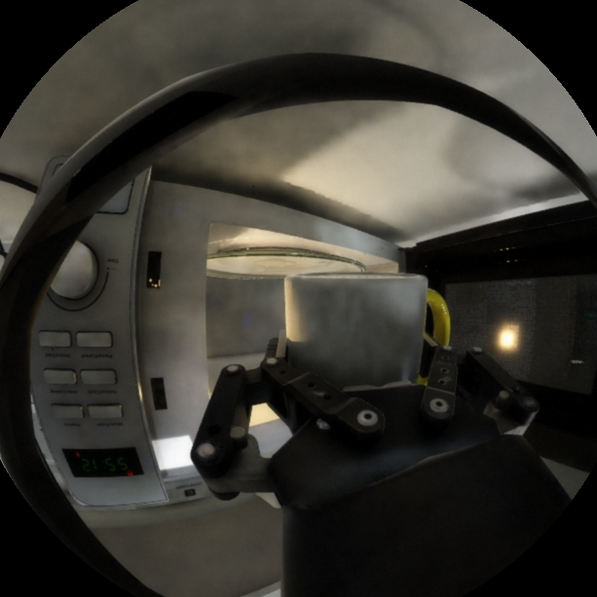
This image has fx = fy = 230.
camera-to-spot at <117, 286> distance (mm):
104
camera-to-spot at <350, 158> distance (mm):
146
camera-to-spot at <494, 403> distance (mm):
71
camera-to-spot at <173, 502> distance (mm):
347
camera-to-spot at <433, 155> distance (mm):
125
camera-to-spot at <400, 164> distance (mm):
145
